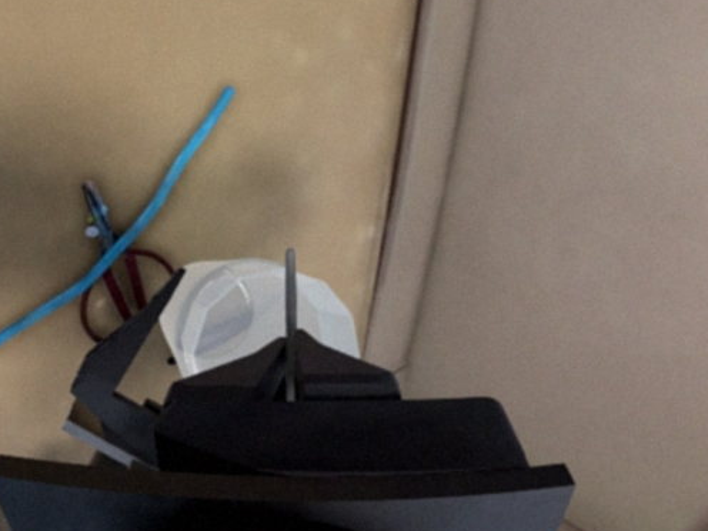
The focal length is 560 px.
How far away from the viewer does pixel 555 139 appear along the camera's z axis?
482 millimetres

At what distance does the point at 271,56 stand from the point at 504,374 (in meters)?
0.427

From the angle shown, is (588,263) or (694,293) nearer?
(694,293)

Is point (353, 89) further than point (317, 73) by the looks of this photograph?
Yes

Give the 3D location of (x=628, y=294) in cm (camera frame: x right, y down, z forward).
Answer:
(25.8, 2.7, 48.2)

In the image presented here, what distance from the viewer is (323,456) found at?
0.098m

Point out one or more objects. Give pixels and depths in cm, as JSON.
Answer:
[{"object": "red handled scissors", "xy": [103, 227], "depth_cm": 32.3}, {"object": "light blue pipe cleaner", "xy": [159, 197], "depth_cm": 33.9}]

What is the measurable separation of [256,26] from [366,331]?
361mm

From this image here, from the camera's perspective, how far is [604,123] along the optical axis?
446 mm

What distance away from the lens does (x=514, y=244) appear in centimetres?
55.0

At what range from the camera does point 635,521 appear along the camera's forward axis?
1.781 ft

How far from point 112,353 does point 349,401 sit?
18.4 centimetres

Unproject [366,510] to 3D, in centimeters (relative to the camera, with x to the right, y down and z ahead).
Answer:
(0.2, 3.9, 8.4)

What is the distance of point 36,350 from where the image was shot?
32.9 cm

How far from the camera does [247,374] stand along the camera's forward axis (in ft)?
0.401

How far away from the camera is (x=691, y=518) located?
19.38 inches

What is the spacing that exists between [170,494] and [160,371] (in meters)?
0.367

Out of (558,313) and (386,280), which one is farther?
(386,280)
